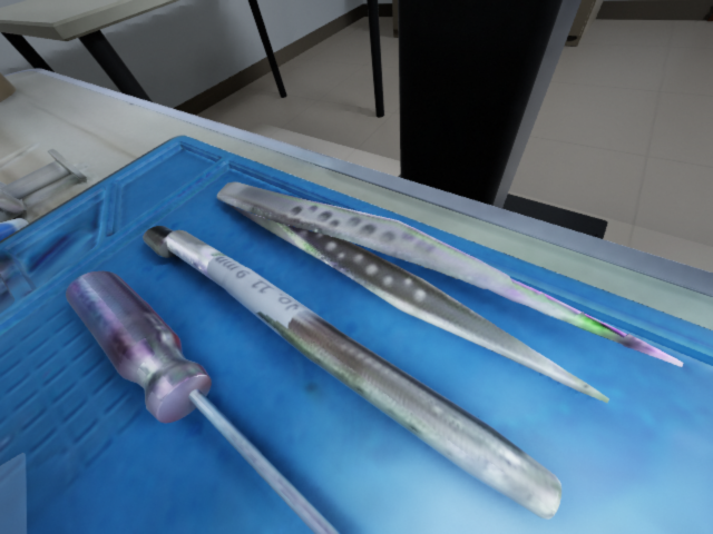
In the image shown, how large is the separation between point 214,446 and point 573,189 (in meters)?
1.392

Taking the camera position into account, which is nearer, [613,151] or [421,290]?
[421,290]

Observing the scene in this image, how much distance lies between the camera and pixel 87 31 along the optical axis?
0.582 meters

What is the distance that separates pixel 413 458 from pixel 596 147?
1.650 metres

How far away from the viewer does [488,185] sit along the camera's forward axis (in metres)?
0.334

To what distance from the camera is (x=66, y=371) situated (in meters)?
0.079

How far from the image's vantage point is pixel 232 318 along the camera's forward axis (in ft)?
0.266

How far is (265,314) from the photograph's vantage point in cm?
6.9

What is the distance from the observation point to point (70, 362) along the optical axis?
8.0 centimetres

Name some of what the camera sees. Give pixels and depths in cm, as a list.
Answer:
- translucent syringe [57,169]: 13.6 cm
- screwdriver [114,319]: 6.8 cm
- tweezers [322,230]: 7.6 cm

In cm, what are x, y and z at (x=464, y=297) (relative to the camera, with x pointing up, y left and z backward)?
(-0.8, -2.9, -7.5)

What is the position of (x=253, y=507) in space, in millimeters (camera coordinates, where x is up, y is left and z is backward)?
(-48, 21, -55)

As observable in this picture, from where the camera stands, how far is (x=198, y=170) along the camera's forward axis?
0.437 ft

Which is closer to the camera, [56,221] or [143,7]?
[56,221]

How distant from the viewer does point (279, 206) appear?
9.1 centimetres

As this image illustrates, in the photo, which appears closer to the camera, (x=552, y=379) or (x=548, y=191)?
(x=552, y=379)

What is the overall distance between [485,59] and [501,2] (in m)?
0.038

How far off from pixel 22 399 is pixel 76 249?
60 millimetres
